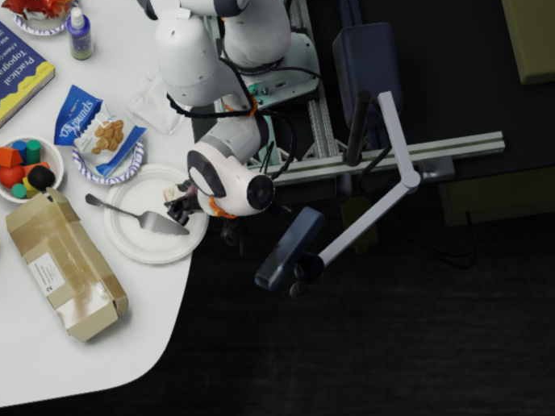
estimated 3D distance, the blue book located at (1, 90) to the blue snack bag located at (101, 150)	0.26 meters
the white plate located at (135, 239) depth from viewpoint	3.39 meters
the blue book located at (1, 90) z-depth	3.44 meters
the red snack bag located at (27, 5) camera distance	3.50 meters
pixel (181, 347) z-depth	4.12 meters
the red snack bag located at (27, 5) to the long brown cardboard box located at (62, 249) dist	0.57 meters
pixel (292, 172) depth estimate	3.43 meters
